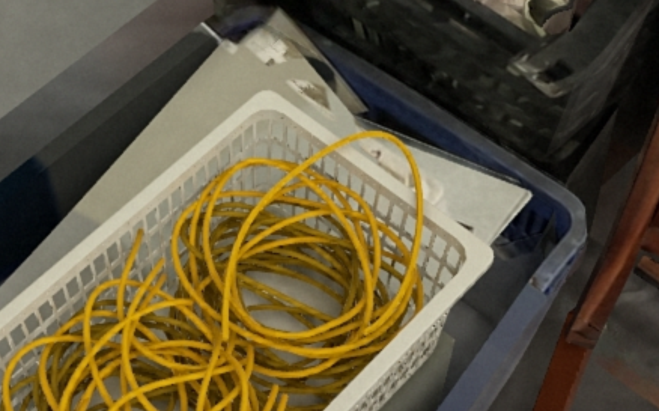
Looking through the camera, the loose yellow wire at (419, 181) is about 1.06 m away.
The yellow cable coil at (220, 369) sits 0.97 m from the camera.
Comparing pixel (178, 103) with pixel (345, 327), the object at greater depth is pixel (178, 103).
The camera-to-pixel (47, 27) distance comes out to 1.72 m.
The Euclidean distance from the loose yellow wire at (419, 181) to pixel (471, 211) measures 0.20 m.
